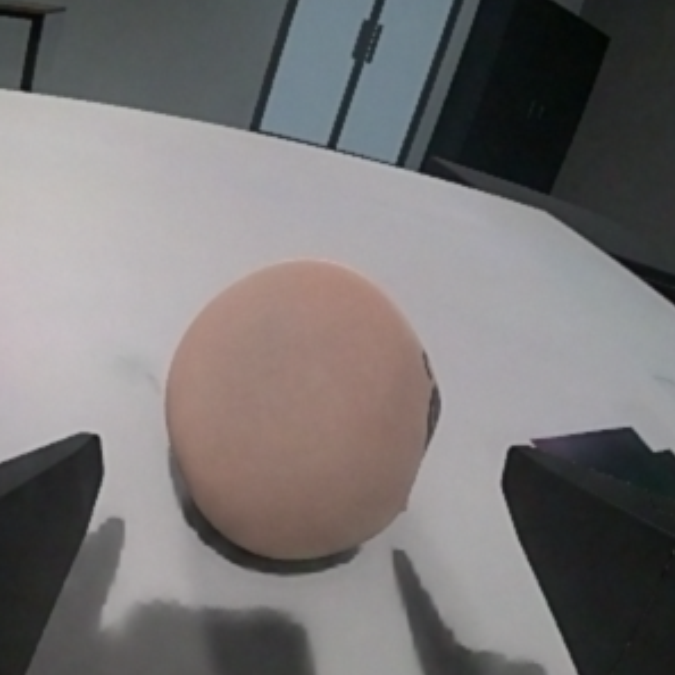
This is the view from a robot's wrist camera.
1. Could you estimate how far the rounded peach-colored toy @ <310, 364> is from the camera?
About 0.123m.
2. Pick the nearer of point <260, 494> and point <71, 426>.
Point <260, 494>.
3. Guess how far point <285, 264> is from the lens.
About 0.152m.
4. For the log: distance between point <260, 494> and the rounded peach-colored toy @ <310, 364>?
About 0.032m.
